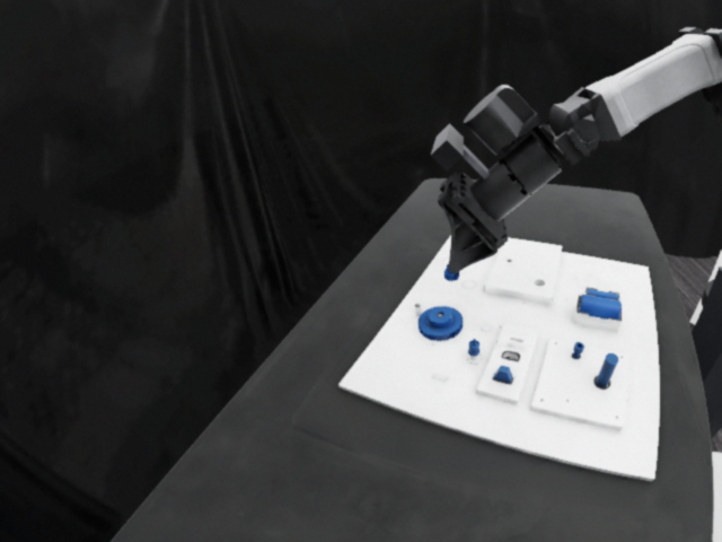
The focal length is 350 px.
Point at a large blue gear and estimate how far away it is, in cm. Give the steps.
Position in the image: (450, 322)
Endpoints: (418, 325), (462, 321)
Size in pixels = sqrt((462 - 418)^2 + (325 - 321)^2) = 44 px
Physical size ≈ 5.9 cm
Depth = focal length * physical size / size in pixels = 350 * 5.9 / 44 = 46.9 cm
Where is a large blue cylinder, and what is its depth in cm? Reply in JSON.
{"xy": [593, 304], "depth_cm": 39.5}
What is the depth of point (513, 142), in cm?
35.0
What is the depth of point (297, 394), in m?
0.429
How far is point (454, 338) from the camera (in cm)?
45.0
